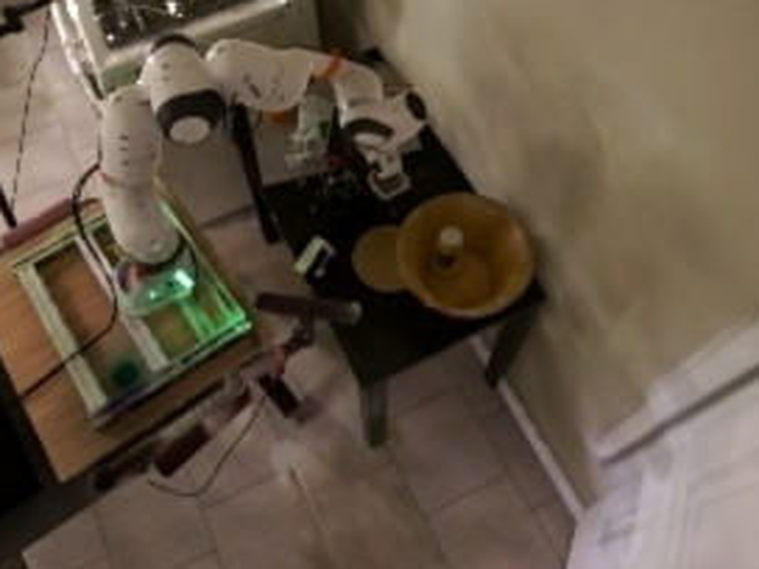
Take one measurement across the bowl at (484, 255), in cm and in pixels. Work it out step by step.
Physical span ≈ 30.9 cm
Edges: (396, 255), (535, 255)
Span in the image = 535 - 396 = 139 px
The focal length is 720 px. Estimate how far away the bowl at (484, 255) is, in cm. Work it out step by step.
Depth = focal length * physical span / span in the image = 720 * 30.9 / 139 = 160.1 cm
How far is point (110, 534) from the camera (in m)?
2.214
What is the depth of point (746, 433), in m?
1.120
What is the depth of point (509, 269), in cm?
168.0
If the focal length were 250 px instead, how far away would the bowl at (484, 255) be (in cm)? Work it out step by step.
Depth = focal length * physical span / span in the image = 250 * 30.9 / 139 = 55.6 cm
